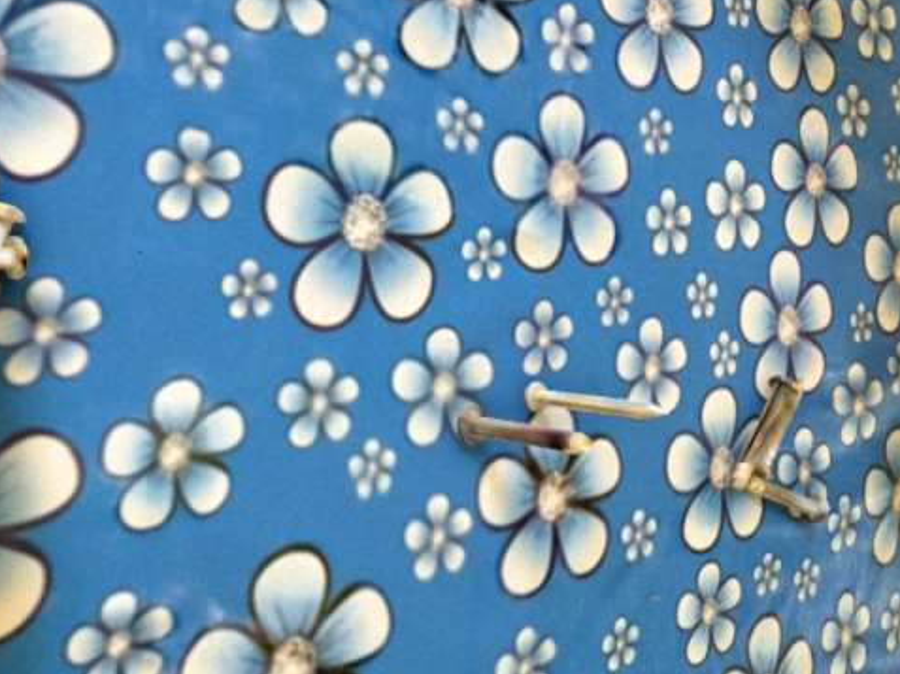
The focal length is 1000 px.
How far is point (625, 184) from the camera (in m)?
0.340
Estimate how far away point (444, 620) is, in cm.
28.9
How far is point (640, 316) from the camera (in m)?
0.343
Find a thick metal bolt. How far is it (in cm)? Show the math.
Location: (746, 469)
Opposite edges: (730, 479), (789, 377)
Size in pixels = √((789 − 730)² + (479 − 377)²) = 118 px
True size ≈ 4.5 cm
Distance from the camera = focal length × true size / size in pixels = 1000 × 4.5 / 118 = 38.1 cm
